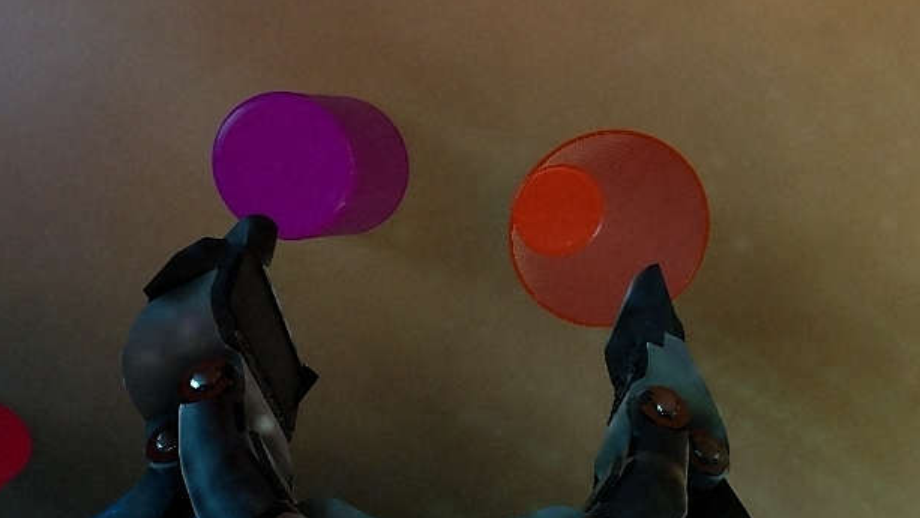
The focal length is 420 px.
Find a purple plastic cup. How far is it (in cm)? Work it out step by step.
Pixel: (330, 182)
Endpoints: (310, 94), (310, 238)
Size in pixels = 238 - 94 = 144 px
Physical size ≈ 5.3 cm
Distance = focal length · physical size / size in pixels = 420 · 5.3 / 144 = 15.5 cm
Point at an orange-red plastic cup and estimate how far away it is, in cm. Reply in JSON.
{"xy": [583, 206], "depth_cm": 23.9}
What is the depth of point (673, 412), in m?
0.077
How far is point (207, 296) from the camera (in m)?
0.083
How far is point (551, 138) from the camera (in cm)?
23.4
